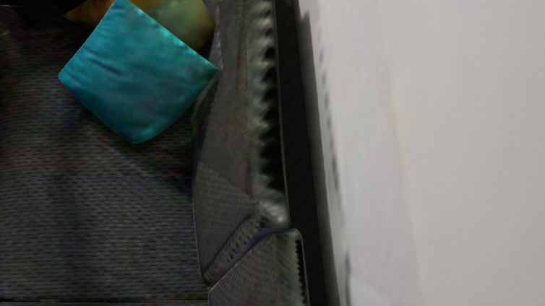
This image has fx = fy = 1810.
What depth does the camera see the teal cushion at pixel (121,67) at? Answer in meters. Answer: The depth is 4.47 meters.
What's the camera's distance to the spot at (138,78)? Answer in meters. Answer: Close to 4.48 meters.
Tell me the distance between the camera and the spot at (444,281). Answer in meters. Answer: The spot at (444,281) sits about 3.60 meters away.
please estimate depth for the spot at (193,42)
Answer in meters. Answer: Depth: 4.56 meters.
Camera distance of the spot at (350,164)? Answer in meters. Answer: About 4.24 meters.
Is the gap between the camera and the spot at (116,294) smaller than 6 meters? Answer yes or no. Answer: yes
